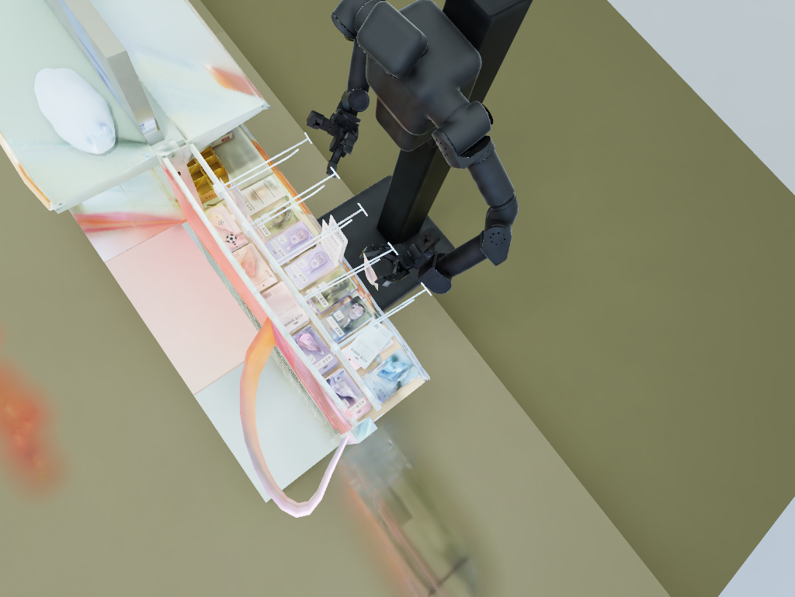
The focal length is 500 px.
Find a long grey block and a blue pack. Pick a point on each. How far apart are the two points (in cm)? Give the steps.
Long grey block: at (139, 111), depth ≈ 121.6 cm
Blue pack: at (383, 375), depth ≈ 156.7 cm
Difference in the image plane ≈ 91.8 cm
Depth difference = 156.7 − 121.6 = 35.1 cm
Straight-line distance = √(difference in the image plane² + depth difference²) = √(91.8² + 35.1²) = 98.3 cm
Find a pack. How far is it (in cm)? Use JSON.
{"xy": [266, 194], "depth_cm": 171.9}
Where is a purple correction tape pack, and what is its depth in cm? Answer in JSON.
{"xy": [307, 263], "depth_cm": 163.6}
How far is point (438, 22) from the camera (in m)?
1.259
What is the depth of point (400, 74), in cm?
116.2
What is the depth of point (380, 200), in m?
2.573
